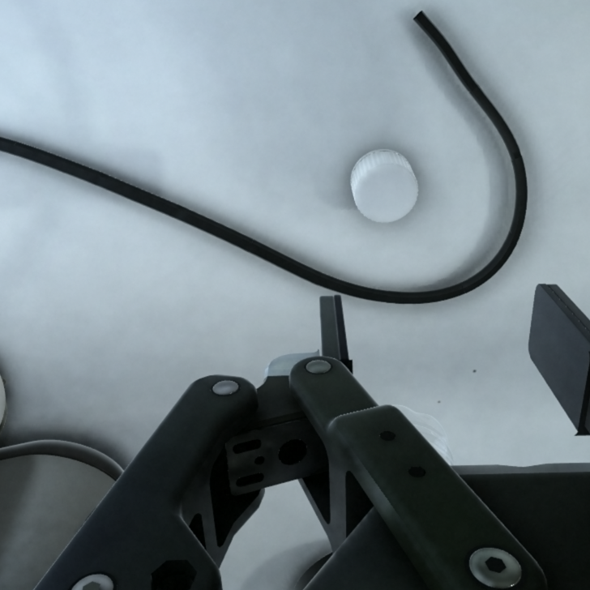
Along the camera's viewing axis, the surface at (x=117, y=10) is 238 millimetres out.
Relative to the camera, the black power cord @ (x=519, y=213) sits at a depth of 268 millimetres.
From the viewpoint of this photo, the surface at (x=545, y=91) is 252 millimetres away.
